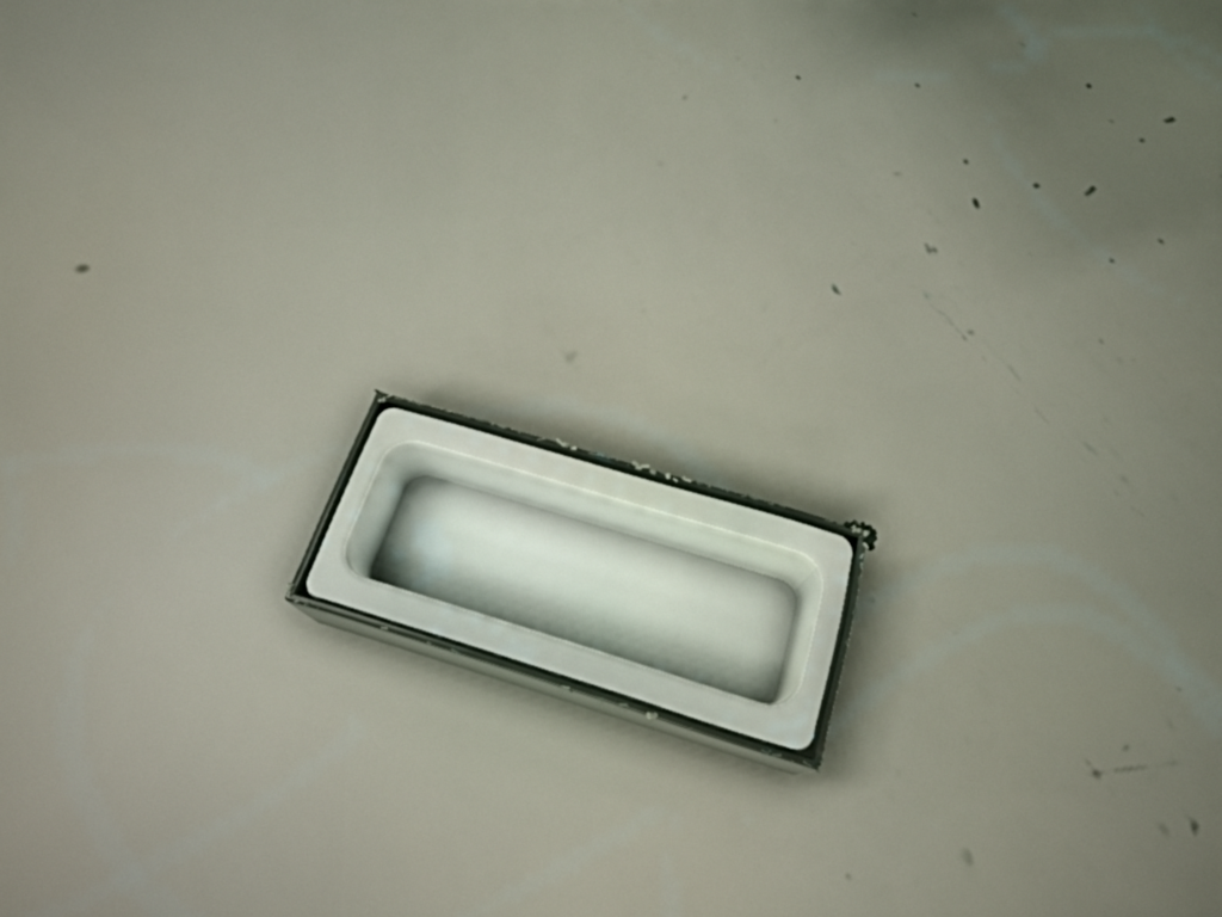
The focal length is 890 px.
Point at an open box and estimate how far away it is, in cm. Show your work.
Position in the image: (512, 585)
Edges: (323, 510), (845, 653)
Size in pixels = √((845 − 323)² + (653 − 510)²) = 541 px
Physical size ≈ 10.6 cm
Distance = focal length × physical size ÷ size in pixels = 890 × 10.6 ÷ 541 = 17.4 cm
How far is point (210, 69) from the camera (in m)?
0.247
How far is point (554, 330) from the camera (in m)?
0.218
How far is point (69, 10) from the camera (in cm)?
25.4
